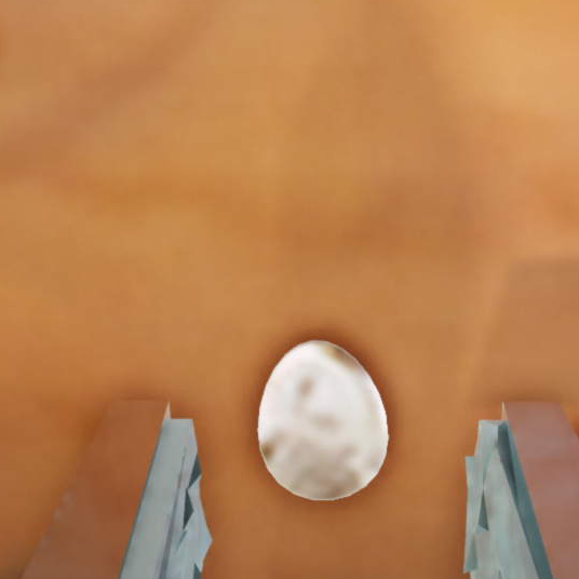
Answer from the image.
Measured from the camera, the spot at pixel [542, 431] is 7.1 cm away.
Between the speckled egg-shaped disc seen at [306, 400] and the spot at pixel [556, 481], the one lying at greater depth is the speckled egg-shaped disc seen at [306, 400].
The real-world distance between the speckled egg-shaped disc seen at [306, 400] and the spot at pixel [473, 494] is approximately 3.0 cm.
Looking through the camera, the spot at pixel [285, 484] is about 10.3 cm away.
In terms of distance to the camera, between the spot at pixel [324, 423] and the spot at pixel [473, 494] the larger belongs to the spot at pixel [324, 423].
